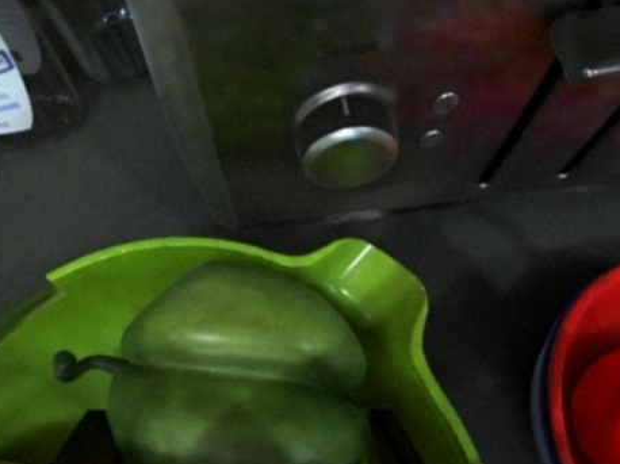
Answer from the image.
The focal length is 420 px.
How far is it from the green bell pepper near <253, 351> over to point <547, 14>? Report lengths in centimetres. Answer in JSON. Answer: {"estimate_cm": 12.4}
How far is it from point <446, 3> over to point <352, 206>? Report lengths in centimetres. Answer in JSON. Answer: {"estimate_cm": 9.9}
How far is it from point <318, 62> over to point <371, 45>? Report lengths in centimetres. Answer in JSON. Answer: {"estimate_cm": 1.5}
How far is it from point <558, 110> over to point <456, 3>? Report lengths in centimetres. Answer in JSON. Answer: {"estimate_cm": 6.7}
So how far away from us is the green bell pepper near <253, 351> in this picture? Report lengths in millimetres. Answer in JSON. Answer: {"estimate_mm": 118}
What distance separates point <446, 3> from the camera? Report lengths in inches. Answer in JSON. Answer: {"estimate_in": 4.5}
